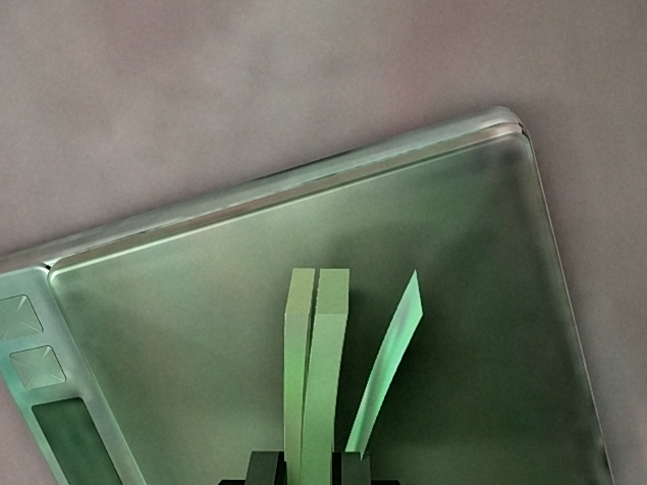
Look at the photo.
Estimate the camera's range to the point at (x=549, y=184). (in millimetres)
184 millimetres
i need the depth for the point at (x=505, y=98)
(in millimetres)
177 millimetres
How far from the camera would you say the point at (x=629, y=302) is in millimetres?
193 millimetres
